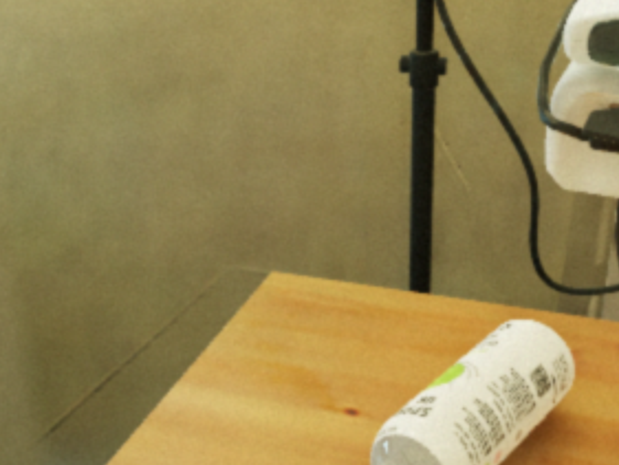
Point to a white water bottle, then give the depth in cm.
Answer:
[472, 428], 55.5 cm

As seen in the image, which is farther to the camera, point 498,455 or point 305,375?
point 305,375

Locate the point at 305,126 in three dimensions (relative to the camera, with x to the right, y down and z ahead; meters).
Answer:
(-0.005, -0.122, 1.218)

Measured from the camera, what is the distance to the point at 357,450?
625 mm

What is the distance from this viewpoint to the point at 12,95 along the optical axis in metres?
1.066

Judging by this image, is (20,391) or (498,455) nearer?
(498,455)

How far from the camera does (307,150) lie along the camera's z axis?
1231mm

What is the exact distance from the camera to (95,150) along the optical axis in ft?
3.687

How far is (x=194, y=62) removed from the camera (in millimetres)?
1134

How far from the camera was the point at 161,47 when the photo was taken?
1.113m

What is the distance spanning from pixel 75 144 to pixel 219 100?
0.166 m

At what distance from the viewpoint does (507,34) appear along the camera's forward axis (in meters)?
1.286

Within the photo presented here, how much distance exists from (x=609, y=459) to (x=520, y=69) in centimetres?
78.2

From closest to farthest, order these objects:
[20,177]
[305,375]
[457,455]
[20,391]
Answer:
[457,455] → [305,375] → [20,177] → [20,391]

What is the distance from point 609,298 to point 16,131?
882mm

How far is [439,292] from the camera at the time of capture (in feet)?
4.581

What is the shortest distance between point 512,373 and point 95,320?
70.6 cm

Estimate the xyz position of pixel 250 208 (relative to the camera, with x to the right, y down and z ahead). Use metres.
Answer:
(-0.071, -0.028, 1.228)
